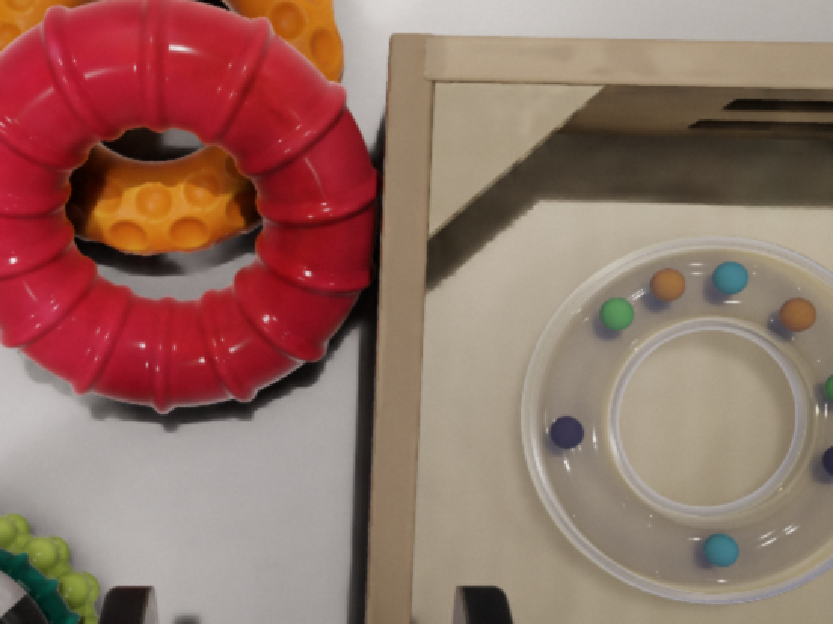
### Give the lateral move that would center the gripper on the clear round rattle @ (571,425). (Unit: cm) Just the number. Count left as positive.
-5.8

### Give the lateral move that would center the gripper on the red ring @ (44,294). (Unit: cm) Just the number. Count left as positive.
+5.6

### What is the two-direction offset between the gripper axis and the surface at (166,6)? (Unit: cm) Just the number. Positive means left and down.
(+2.7, -7.5)

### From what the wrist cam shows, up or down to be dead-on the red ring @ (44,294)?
up

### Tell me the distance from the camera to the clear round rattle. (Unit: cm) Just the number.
20.3

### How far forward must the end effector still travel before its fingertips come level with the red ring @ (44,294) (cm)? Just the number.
7.6

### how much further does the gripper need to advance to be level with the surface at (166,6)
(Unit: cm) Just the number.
8.3

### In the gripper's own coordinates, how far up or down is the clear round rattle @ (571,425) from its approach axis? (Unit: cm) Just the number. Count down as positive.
+1.1

